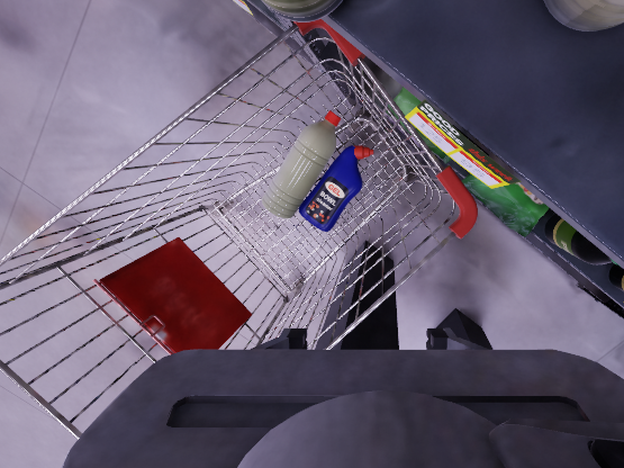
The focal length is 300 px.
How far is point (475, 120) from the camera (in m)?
0.239
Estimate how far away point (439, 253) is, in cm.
117.1
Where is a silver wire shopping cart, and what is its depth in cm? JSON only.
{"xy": [179, 285], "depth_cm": 61.6}
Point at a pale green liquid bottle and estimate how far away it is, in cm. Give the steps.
Location: (322, 138)
Endpoints: (273, 213), (330, 122)
Size in pixels = sqrt((330 - 273)^2 + (213 - 122)^2) = 107 px
Physical size ≈ 22.4 cm
Depth = focal length * physical size / size in pixels = 300 * 22.4 / 107 = 62.8 cm
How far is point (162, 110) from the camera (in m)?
1.129
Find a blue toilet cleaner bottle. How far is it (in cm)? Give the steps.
Location: (340, 191)
Endpoints: (311, 223), (357, 161)
Size in pixels = sqrt((357 - 311)^2 + (223 - 161)^2) = 77 px
Physical size ≈ 17.2 cm
Depth = focal length * physical size / size in pixels = 300 * 17.2 / 77 = 67.0 cm
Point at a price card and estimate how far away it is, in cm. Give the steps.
Location: (440, 128)
Endpoints: (413, 108), (504, 185)
Size in pixels = sqrt((504 - 413)^2 + (185 - 108)^2) = 119 px
Physical size ≈ 10.8 cm
Depth = focal length * physical size / size in pixels = 300 * 10.8 / 119 = 27.2 cm
